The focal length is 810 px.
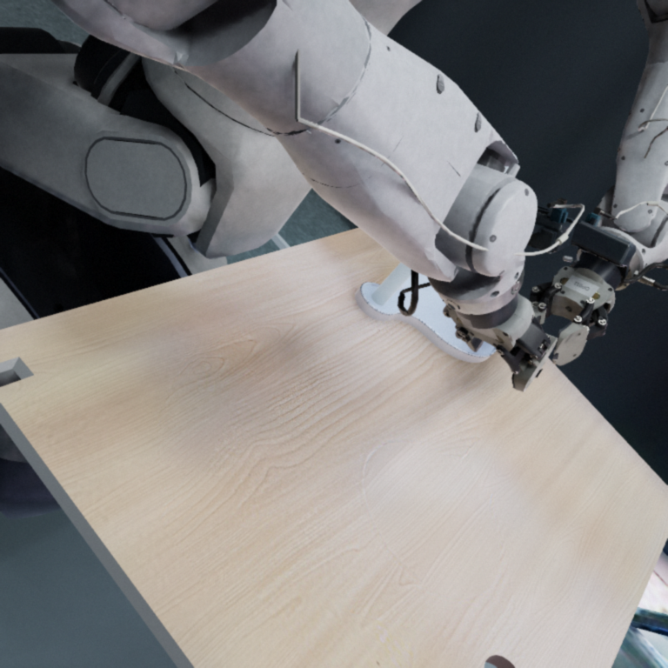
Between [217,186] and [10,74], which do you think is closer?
[217,186]

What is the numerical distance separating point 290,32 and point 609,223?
29.53 inches

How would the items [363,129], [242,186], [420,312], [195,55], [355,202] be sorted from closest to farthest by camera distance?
[195,55], [363,129], [355,202], [242,186], [420,312]

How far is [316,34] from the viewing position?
405 millimetres

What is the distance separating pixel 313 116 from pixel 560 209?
0.367 meters

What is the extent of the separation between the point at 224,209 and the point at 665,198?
0.593m

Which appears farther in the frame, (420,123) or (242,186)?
(242,186)

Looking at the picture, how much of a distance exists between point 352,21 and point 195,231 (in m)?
0.577

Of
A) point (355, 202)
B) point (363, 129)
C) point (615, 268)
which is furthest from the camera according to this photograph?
point (615, 268)

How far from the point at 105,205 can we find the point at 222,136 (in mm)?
209

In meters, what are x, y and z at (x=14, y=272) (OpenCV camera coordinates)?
(-0.465, -0.089, 1.181)

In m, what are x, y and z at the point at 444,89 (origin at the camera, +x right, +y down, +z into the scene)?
(0.068, -0.149, 0.494)

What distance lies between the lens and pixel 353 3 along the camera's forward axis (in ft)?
2.546

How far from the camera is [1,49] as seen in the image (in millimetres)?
1084

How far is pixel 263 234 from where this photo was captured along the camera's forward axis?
1.023 metres

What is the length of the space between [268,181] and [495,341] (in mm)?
334

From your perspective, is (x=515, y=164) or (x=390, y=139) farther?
(x=515, y=164)

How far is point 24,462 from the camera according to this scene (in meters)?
1.025

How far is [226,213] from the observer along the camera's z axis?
0.932 meters

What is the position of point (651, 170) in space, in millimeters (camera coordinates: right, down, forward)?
(393, -203, 1002)

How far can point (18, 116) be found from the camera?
1.033 meters

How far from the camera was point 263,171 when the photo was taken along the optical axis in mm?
901

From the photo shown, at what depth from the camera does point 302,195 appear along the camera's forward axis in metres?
1.005
